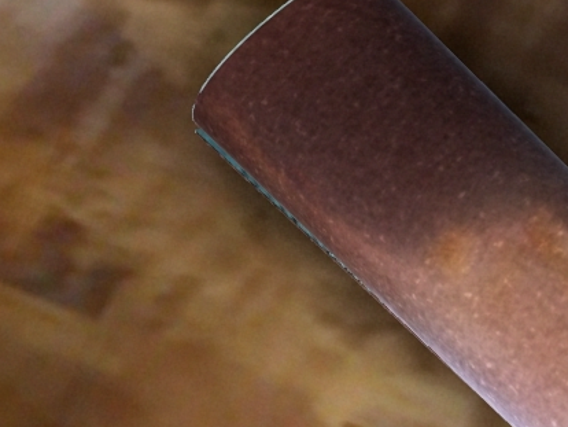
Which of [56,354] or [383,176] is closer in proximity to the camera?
[383,176]

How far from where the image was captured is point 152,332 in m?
0.225

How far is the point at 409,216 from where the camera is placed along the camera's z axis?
0.202m

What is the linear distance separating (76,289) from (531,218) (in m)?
0.073

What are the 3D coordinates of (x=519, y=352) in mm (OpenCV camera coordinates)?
(31, 19, 195)

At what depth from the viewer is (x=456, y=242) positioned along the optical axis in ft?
0.655

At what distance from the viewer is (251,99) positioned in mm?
213

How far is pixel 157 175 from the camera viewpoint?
234 mm

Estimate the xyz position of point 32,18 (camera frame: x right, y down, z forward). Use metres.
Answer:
(-0.042, -0.033, 0.245)

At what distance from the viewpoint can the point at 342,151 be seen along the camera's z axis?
0.678 feet

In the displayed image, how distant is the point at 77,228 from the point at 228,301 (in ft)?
0.089

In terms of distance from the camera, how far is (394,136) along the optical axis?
0.675 ft

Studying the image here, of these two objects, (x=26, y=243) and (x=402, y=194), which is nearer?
(x=402, y=194)

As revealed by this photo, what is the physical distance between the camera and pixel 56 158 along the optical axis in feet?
0.774

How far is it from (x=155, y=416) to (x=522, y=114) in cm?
7.5

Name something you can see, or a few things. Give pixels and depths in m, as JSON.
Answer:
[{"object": "reddish-brown cylinder", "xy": [508, 309], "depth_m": 0.196}]

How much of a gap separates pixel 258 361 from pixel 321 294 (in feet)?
0.046
